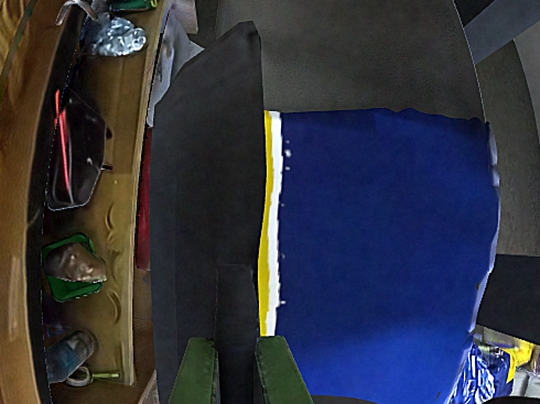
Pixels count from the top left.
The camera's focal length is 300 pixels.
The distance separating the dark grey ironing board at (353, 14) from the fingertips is 31.3 centimeters.
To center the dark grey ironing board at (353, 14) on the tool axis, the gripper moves 12.3 centimeters to the right and 24.5 centimeters up.
